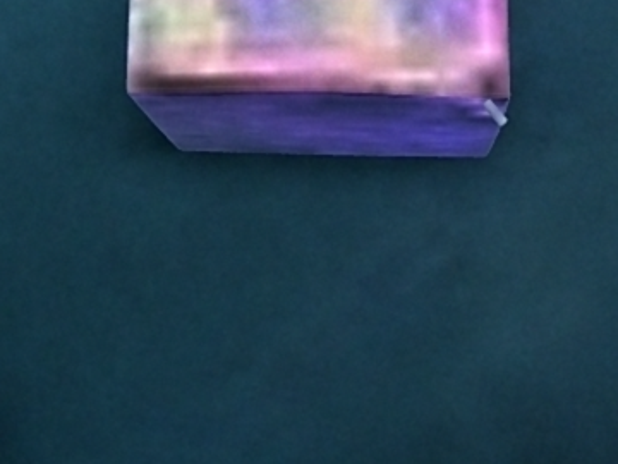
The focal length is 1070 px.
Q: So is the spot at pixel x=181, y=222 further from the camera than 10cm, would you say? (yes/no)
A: yes
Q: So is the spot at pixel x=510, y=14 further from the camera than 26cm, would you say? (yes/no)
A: no
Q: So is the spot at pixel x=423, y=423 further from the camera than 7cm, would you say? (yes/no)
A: yes
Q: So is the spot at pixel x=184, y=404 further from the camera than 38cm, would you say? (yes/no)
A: no
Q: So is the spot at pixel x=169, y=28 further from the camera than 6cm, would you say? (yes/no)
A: yes
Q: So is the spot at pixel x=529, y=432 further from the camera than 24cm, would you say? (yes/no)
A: no
